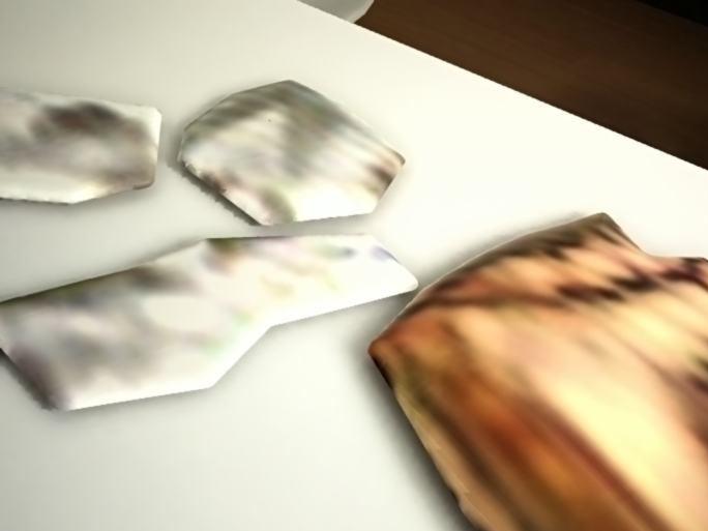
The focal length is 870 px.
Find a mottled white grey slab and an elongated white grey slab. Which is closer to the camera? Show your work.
Mottled white grey slab: pixel (265, 130), depth ≈ 36.1 cm
Elongated white grey slab: pixel (192, 320), depth ≈ 28.5 cm
Compare the depths: 28.5 < 36.1
Closer: elongated white grey slab
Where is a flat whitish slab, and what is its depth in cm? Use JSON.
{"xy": [70, 171], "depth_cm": 32.9}
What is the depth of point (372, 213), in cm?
34.5
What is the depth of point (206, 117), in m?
0.367
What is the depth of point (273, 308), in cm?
29.3
